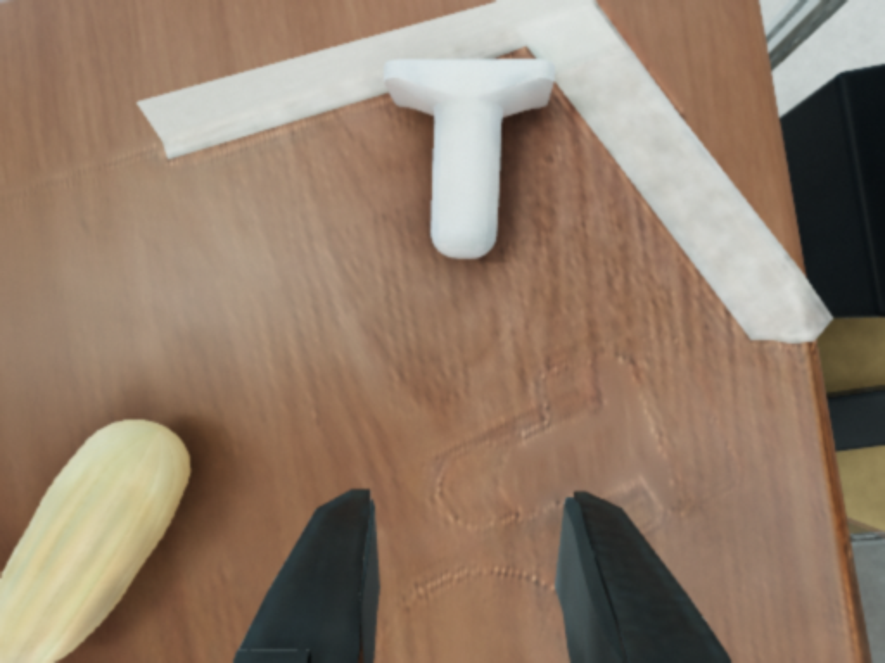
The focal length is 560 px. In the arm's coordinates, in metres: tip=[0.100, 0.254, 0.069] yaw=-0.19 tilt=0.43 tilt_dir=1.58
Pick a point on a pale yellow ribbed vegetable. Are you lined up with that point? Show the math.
Pale yellow ribbed vegetable: pixel (80, 524)
Going straight down, the gripper lands at: (476, 460)
Error right in the image ~ -0.108 m
Error up in the image ~ -0.012 m
Image right, in the arm's axes = (cos(yaw), sin(yaw)) = (cos(-0.19), sin(-0.19)) = (0.982, -0.189)
Image up, in the arm's axes = (-sin(yaw), cos(yaw)) = (0.189, 0.982)
Move = error right * image right + error up * image up = -0.108 * (0.982, -0.189) + (-0.012) * (0.189, 0.982) = (-0.108, 0.009) m
Target = tip + move = (0.100, 0.254) + (-0.108, 0.009) = (-0.008, 0.263) m
Length of the move = sqrt((-0.108)**2 + 0.009**2) = 0.108 m
Lined up (within 0.02 m)? 0.108 >= 0.02, so no
